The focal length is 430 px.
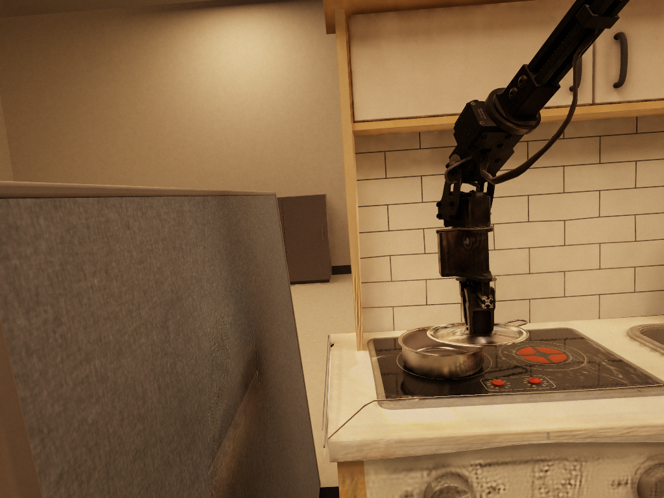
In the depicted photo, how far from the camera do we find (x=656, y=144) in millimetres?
598

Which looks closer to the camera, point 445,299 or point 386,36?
point 386,36

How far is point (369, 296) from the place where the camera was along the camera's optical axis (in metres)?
0.634

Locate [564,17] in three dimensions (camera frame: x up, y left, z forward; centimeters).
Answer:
(16.1, -16.1, 30.0)

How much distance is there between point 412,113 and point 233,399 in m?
0.447

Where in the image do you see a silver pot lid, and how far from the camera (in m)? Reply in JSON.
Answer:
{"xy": [500, 332], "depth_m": 0.441}

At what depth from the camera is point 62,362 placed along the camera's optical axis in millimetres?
267

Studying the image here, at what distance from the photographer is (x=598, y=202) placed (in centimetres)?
61.0

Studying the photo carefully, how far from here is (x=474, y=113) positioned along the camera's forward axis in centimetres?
36.2

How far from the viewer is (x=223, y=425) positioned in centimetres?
54.1

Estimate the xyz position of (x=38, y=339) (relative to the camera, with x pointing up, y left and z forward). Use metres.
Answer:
(-0.052, 0.170, 0.250)

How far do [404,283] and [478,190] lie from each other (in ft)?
0.719

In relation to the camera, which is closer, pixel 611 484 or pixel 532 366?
pixel 611 484

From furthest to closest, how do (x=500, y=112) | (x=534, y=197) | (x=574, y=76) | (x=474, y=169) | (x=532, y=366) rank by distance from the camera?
(x=534, y=197), (x=532, y=366), (x=474, y=169), (x=500, y=112), (x=574, y=76)

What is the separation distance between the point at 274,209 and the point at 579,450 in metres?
0.924

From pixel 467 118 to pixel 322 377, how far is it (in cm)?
191.7

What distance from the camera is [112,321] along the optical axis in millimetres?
328

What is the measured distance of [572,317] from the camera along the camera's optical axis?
63.1cm
